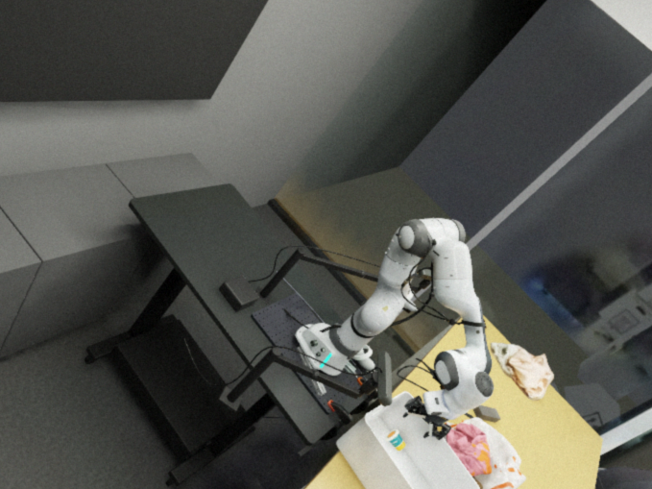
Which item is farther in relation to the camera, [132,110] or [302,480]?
[302,480]

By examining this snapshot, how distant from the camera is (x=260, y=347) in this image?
2.013m

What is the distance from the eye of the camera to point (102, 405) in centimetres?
246.5

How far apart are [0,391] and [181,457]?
2.646 feet

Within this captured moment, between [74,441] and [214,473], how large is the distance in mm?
667

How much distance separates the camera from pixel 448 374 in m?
1.647

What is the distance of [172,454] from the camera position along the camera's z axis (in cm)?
251.4

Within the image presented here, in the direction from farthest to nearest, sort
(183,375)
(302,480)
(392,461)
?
1. (302,480)
2. (183,375)
3. (392,461)

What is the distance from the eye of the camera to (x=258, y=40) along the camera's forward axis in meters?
2.714

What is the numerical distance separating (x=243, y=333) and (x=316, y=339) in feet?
0.882

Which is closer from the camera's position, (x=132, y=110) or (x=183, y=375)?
(x=132, y=110)

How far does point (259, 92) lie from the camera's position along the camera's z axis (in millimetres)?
3102

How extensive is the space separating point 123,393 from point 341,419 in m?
1.166

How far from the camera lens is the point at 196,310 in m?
3.252

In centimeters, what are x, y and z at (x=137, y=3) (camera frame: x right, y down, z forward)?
(-62.8, -79.9, 189.0)

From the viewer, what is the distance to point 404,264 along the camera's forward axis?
72.15 inches

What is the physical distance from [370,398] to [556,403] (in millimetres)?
1210

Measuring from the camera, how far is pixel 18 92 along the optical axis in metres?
1.786

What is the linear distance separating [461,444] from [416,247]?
0.795 metres

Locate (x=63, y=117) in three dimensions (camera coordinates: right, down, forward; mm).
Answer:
(-999, -482, 2116)

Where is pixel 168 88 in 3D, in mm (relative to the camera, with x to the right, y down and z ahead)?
(-660, -648, 2365)

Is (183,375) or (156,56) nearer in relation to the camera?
(156,56)

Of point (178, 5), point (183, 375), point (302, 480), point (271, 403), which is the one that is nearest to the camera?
point (178, 5)
